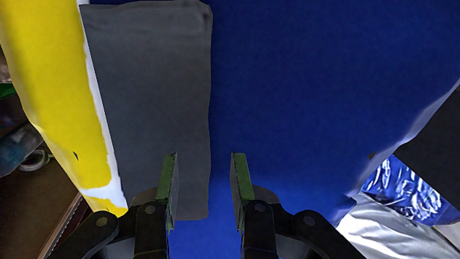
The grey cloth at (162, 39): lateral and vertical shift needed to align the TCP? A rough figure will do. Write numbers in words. left: three centimetres, then up: seven centimetres
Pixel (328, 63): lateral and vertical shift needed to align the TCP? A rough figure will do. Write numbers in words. right: eight centimetres, then up: five centimetres
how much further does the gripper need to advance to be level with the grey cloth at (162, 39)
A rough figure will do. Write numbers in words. three centimetres
